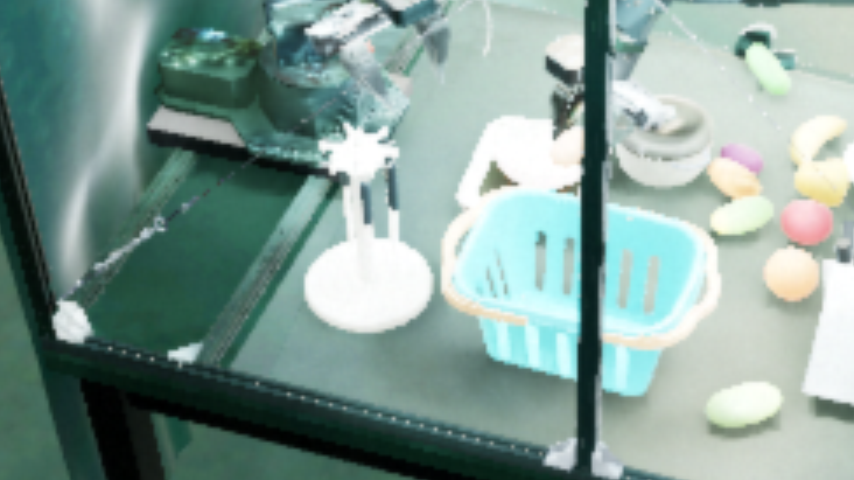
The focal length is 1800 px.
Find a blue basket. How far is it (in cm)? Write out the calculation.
Pixel: (523, 208)
Opposite edges: (507, 360), (513, 186)
Size in pixels = sqrt((513 - 507)^2 + (360 - 186)^2) = 174 px
Physical size: about 18.7 cm
Distance = focal length * physical size / size in pixels = 1800 * 18.7 / 174 = 193.4 cm
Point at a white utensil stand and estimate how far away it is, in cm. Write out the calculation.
Pixel: (358, 292)
Opposite edges: (367, 136), (367, 331)
Size in pixels = 331 - 136 = 195 px
Physical size: about 22.0 cm
Distance = focal length * physical size / size in pixels = 1800 * 22.0 / 195 = 203.1 cm
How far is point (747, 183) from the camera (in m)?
2.077
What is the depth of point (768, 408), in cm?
185.1
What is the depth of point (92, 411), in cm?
202.8
